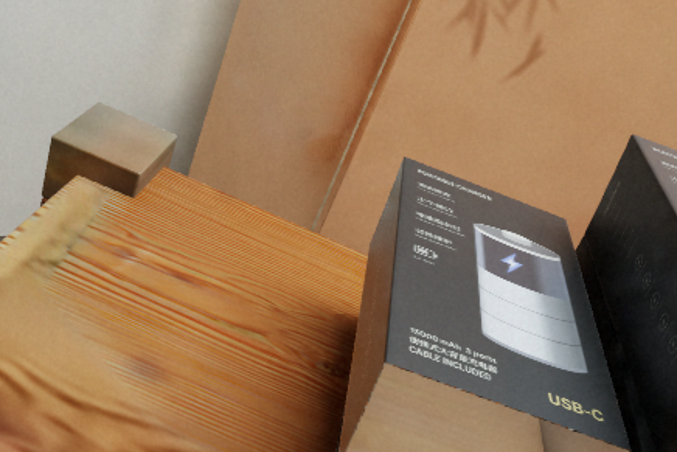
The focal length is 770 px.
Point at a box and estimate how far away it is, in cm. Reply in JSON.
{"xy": [430, 368], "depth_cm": 28.8}
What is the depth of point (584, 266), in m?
0.421
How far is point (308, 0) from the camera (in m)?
1.140
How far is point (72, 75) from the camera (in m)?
1.413
